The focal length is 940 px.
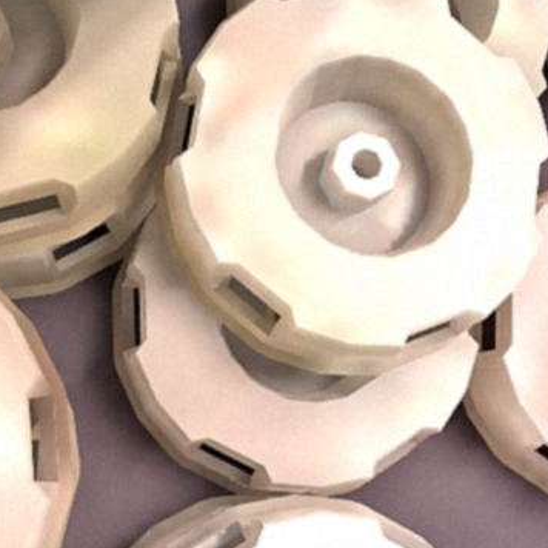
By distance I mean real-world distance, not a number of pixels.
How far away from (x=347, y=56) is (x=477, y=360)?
61 millimetres

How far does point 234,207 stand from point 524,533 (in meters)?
0.09

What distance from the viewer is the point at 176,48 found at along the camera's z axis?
15.2 centimetres

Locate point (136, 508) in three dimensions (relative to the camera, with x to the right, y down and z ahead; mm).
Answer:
(-24, 41, 164)

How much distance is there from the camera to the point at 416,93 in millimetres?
155

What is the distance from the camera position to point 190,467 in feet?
0.54

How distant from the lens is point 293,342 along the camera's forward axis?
0.15 metres

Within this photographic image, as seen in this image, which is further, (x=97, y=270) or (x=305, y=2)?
(x=97, y=270)

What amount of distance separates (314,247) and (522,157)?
3.8 cm

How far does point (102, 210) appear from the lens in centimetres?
15.4

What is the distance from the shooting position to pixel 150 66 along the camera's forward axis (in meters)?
0.14

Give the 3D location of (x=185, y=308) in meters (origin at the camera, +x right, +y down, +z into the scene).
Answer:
(-0.014, 0.006, 0.154)

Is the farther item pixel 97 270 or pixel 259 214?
pixel 97 270

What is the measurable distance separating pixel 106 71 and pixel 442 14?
2.16 inches

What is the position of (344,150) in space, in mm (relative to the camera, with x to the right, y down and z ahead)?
(11, -20, 151)

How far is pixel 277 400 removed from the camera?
0.503 ft

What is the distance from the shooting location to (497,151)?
150mm

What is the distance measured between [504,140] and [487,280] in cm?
2.4

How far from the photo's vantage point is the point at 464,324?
15.0 centimetres
